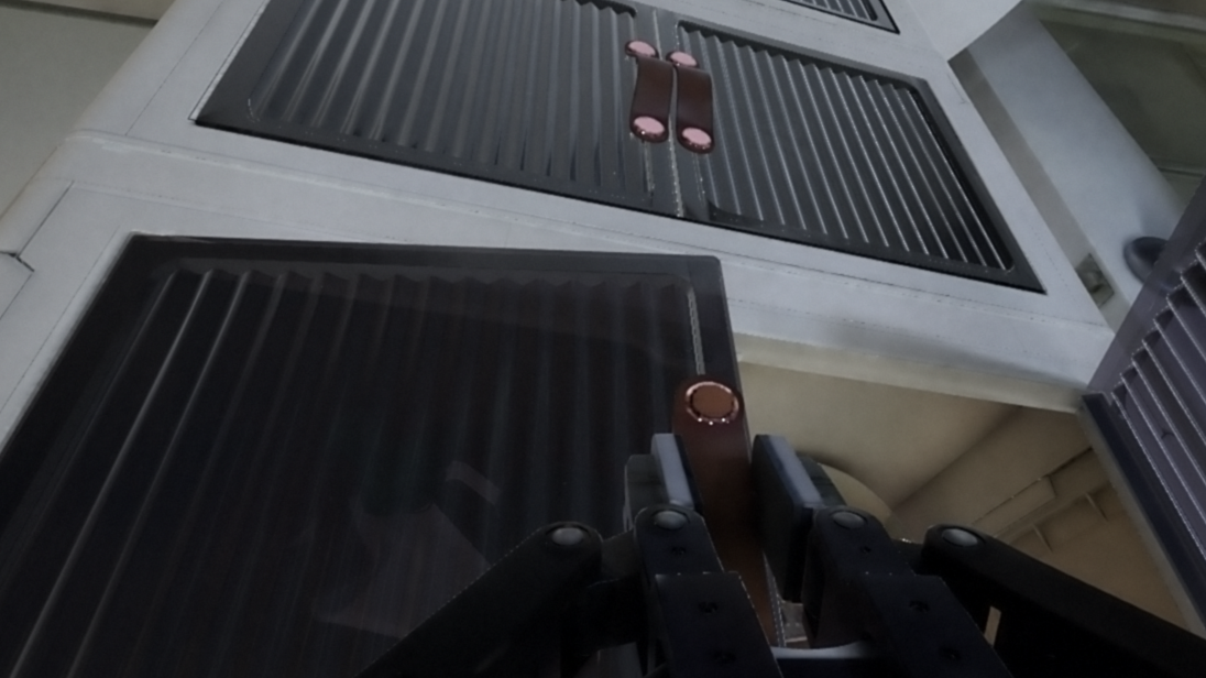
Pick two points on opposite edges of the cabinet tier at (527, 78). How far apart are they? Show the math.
Actual span ≈ 45.3 cm
Edges: (166, 11), (1012, 168)
Apparent span = √((1012 − 166)² + (168 − 11)²) = 860 px
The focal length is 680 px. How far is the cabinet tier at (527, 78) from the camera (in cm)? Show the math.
Depth = focal length × actual span ÷ apparent span = 680 × 45.3 ÷ 860 = 35.8 cm
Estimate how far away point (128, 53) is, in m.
0.85
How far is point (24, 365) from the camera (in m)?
0.18
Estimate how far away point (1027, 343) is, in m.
0.32
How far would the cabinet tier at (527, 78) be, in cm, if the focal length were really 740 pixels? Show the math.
Depth = focal length × actual span ÷ apparent span = 740 × 45.3 ÷ 860 = 39.0 cm
